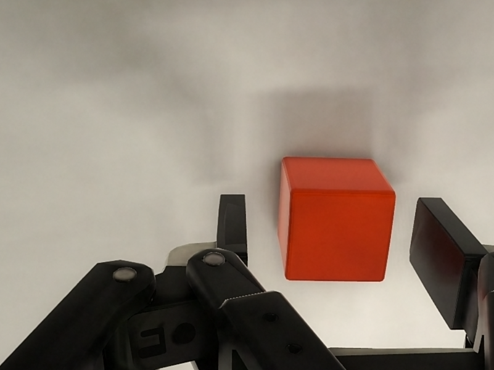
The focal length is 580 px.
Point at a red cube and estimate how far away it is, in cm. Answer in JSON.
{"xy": [316, 227], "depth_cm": 16.2}
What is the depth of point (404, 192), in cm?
19.2
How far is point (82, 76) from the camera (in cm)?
17.0
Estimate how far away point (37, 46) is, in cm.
16.6
